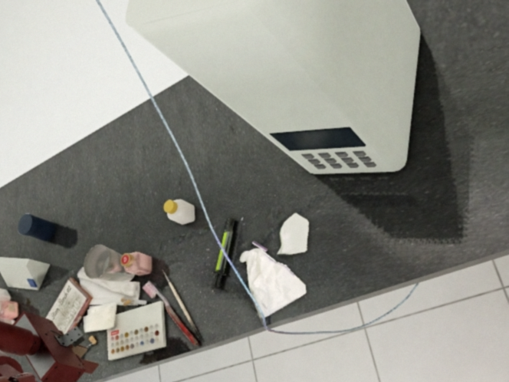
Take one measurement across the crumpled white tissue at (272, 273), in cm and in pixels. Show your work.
True size ≈ 8.2 cm
Edge pixels: (249, 287), (286, 266)
Size in pixels = √((286 - 249)² + (287 - 266)²) = 43 px
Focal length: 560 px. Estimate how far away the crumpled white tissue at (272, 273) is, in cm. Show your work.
Depth = focal length × true size / size in pixels = 560 × 8.2 / 43 = 106.8 cm
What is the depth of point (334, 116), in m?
0.771
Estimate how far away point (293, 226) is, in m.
1.019
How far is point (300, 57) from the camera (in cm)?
63.9
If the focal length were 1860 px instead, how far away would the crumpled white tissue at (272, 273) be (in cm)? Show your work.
Depth = focal length × true size / size in pixels = 1860 × 8.2 / 43 = 354.7 cm
